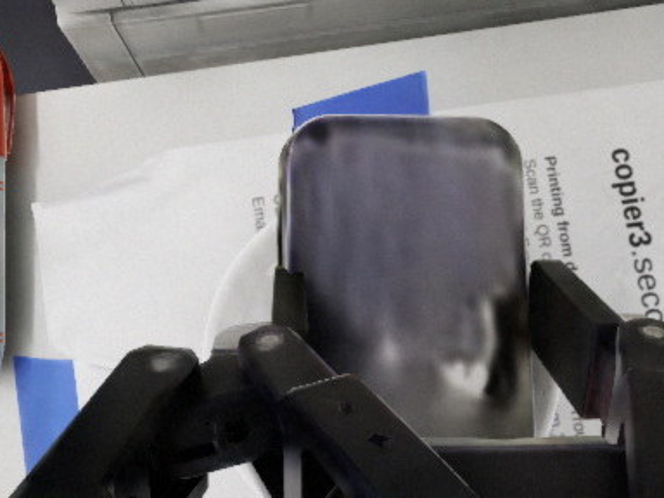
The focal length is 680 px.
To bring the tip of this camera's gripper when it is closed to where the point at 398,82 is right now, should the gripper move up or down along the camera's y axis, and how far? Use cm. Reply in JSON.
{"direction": "up", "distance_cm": 8.2}

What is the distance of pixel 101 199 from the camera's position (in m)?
0.28

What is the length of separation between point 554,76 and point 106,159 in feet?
0.64

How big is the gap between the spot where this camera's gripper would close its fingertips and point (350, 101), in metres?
0.14

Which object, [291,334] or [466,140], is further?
[466,140]

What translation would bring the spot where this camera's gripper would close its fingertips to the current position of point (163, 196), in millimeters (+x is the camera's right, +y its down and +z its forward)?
(-90, -32, 103)

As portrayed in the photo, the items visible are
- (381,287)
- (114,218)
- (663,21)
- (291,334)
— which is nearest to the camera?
(291,334)

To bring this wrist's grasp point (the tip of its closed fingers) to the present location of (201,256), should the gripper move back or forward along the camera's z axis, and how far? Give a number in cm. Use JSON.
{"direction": "forward", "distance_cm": 10.2}

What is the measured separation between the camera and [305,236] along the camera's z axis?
16.0 cm

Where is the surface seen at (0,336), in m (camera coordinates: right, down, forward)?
(-0.128, 0.034, 0.256)

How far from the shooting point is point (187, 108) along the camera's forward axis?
0.937ft

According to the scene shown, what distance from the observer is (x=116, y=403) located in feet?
0.34

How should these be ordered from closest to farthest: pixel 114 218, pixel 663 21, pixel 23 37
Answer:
pixel 114 218
pixel 663 21
pixel 23 37

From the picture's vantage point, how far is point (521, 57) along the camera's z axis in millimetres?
296

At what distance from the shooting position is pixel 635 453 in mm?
88

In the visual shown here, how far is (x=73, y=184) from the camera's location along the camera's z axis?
10.96 inches

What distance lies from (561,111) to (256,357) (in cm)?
22.3

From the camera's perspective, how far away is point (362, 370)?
6.22 inches

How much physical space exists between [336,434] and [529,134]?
0.23 meters

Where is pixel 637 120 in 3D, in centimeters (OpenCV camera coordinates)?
(12.9, -5.5, 29.5)

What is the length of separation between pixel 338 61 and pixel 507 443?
22.1cm

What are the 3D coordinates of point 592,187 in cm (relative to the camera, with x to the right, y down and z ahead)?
(10.9, -2.6, 29.0)

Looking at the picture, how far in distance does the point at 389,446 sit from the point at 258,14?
0.24 meters

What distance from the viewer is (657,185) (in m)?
0.29

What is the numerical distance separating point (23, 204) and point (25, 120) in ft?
0.12

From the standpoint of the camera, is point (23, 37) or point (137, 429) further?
point (23, 37)

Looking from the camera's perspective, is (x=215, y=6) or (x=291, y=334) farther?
(x=215, y=6)
